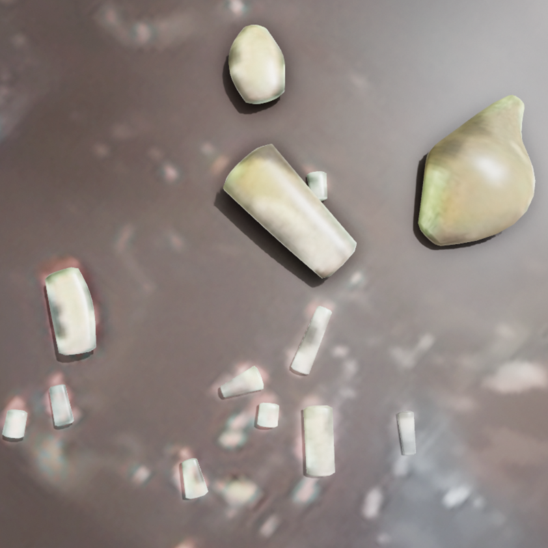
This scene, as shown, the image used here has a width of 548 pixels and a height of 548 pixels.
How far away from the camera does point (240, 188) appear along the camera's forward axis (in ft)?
0.352

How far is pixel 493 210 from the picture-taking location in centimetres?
10.7

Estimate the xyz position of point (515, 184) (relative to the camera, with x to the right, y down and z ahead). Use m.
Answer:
(0.056, -0.021, 0.107)

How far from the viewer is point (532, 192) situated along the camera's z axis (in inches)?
4.34

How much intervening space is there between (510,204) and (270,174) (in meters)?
0.057

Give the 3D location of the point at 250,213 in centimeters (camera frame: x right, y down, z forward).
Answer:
(-0.6, -1.4, 10.9)

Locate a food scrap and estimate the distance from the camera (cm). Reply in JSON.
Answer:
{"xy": [483, 178], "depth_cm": 10.6}

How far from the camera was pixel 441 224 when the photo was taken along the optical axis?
10.9 centimetres

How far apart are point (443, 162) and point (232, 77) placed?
0.179 ft

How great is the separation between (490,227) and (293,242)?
47mm

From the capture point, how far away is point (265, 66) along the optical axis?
0.369 ft

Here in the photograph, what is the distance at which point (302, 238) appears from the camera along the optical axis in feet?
0.347

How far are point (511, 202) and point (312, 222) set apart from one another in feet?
0.155

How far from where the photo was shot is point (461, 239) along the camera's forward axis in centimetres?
10.9

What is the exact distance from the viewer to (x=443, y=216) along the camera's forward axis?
0.108 m
